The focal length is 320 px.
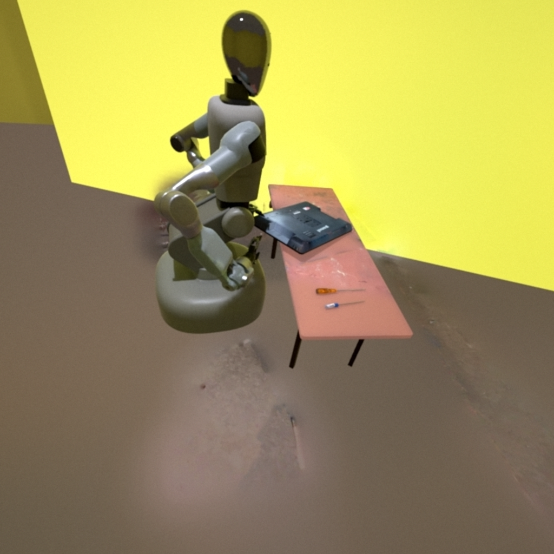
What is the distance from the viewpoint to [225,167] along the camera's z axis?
102.5 cm

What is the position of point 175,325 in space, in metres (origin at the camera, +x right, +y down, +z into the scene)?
(-0.492, 0.237, 1.549)

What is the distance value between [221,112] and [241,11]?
301 mm

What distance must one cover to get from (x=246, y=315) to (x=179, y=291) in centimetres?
34.4

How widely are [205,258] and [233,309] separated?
1.616ft

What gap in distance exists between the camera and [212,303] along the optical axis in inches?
58.51

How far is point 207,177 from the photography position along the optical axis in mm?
1000

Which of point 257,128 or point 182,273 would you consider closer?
point 257,128

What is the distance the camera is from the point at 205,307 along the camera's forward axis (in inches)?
58.12

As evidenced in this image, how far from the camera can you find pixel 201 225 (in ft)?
3.419

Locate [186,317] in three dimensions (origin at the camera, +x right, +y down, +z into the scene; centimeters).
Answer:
(-42.1, 19.0, 148.5)

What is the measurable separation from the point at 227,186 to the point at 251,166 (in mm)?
134

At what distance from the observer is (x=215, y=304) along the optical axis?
1487mm

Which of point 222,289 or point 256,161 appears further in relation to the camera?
point 222,289

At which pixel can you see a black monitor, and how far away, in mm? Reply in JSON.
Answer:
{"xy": [286, 226], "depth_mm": 1523}

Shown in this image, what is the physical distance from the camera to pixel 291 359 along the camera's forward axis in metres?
1.520

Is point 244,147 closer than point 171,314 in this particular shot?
Yes

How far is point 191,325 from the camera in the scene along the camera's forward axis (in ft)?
4.988
